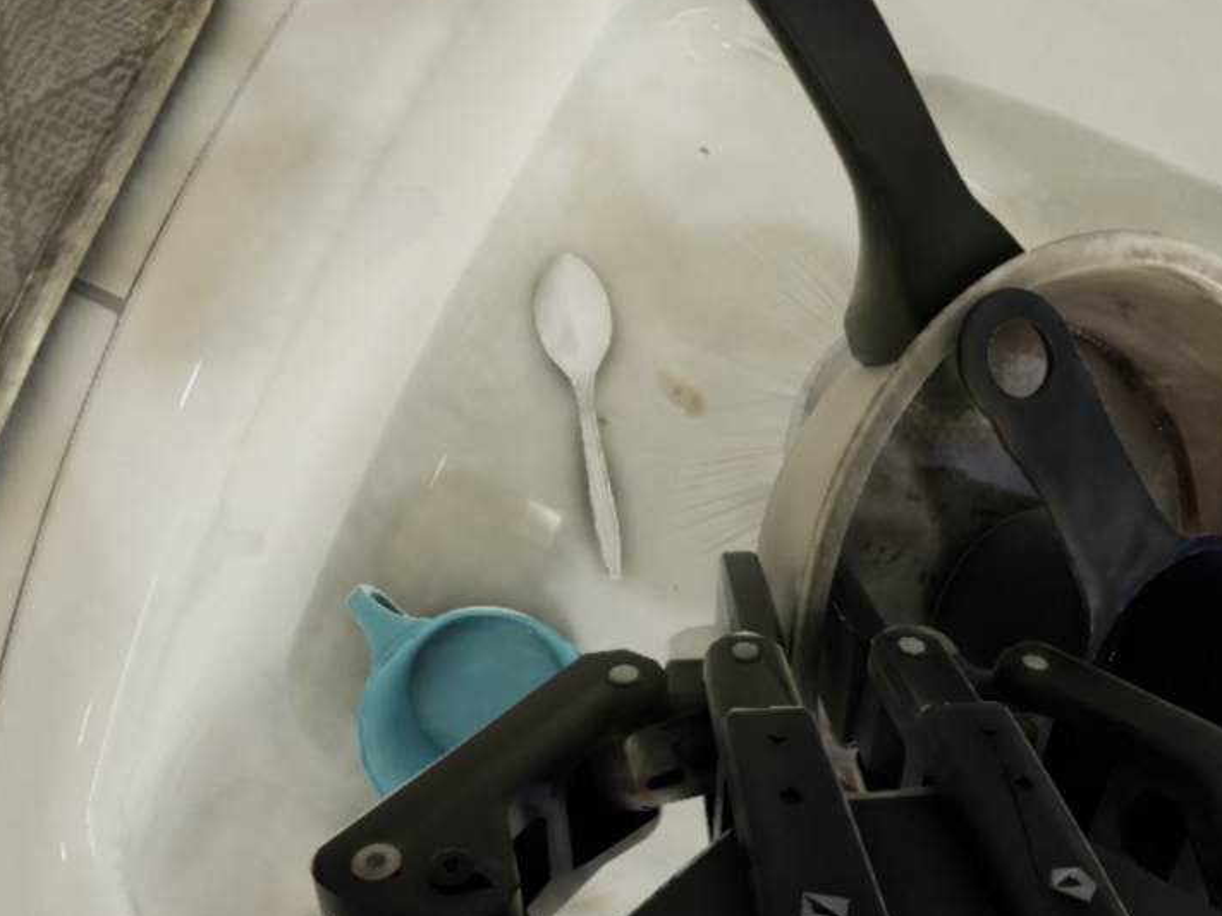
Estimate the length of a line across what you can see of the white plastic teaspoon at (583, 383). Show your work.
Physical size ≈ 14.2 cm
Opposite edges: (562, 254), (616, 578)
Apparent size = sqrt((616 - 562)^2 + (578 - 254)^2) = 328 px
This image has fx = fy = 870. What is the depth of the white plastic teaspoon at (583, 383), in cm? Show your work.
Distance from the camera = focal length * physical size / apparent size = 870 * 14.2 / 328 = 37.7 cm
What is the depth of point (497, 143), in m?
0.266
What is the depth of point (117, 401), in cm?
15.9
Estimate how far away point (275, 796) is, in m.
0.302
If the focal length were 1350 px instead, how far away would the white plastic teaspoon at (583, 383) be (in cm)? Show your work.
Distance from the camera = focal length * physical size / apparent size = 1350 * 14.2 / 328 = 58.4 cm
